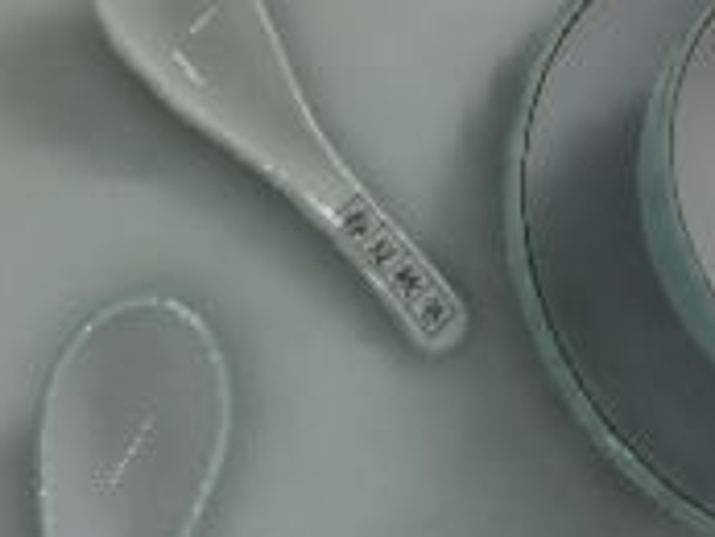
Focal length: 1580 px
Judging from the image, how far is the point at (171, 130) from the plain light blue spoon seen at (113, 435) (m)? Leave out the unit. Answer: 0.081
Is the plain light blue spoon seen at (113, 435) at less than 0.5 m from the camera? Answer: yes
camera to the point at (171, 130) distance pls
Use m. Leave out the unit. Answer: 0.392
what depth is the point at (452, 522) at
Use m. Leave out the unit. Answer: 0.385
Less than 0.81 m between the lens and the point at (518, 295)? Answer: yes
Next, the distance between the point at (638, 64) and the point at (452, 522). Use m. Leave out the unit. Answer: 0.134
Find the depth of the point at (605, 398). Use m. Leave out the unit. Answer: 0.389
